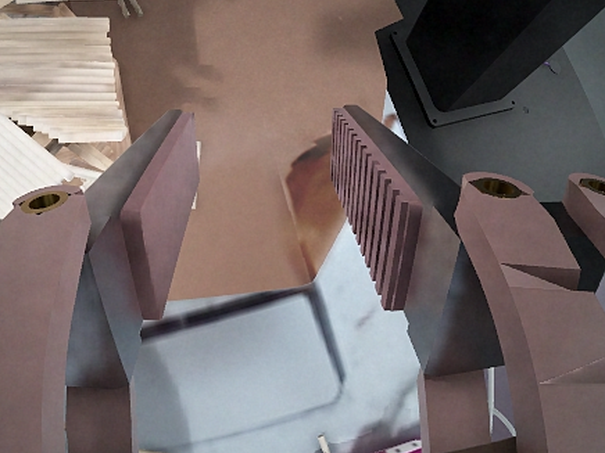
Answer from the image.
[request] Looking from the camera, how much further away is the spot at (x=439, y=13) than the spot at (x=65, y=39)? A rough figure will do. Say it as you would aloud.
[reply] Thirty-one centimetres
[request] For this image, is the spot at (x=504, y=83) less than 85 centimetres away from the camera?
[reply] Yes
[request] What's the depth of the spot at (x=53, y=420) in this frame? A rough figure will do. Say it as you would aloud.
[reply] Two centimetres
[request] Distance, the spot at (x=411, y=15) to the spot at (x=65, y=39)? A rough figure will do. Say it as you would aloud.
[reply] Sixty-one centimetres
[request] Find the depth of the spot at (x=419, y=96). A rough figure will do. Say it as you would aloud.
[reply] Sixty centimetres
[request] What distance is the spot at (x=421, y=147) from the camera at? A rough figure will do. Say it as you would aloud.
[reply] Sixty centimetres
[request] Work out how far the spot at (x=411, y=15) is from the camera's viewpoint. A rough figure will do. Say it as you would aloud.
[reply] Sixty-four centimetres
